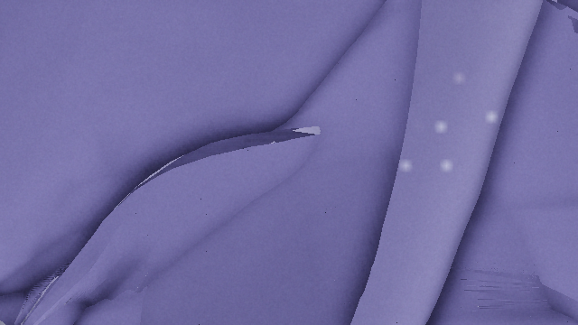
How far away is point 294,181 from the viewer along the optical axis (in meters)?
0.039

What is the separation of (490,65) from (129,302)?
3.1 centimetres

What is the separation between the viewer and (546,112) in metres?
0.026

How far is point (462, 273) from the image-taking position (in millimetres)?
25

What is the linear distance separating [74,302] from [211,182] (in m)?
0.015

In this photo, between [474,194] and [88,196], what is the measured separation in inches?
1.27

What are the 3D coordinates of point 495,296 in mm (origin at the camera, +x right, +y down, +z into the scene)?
(11, 7, 23)

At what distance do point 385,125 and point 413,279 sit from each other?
1.8cm

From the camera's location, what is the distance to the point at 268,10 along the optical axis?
0.043 metres

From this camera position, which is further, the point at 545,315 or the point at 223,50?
the point at 223,50

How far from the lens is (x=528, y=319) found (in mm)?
22

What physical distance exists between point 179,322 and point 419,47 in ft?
0.083

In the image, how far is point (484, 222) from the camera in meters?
0.026

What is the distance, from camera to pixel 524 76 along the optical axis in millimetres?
28

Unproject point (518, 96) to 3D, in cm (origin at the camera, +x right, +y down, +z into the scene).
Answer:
(1.4, -0.4, 2.8)

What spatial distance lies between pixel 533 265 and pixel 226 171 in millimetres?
26

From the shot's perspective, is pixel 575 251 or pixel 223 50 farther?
pixel 223 50

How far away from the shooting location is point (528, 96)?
27mm

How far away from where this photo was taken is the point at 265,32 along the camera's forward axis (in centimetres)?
4.4

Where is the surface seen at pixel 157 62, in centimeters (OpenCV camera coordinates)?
(-1.2, -0.9, 4.1)
